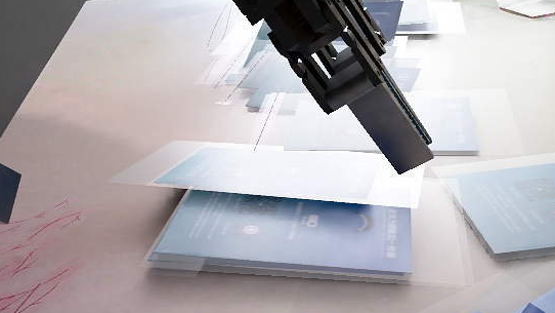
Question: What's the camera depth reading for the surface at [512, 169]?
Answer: ~355 mm

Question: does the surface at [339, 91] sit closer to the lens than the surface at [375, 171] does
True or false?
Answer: true

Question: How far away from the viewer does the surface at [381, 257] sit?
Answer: ~285 mm

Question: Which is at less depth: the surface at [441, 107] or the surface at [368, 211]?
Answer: the surface at [368, 211]

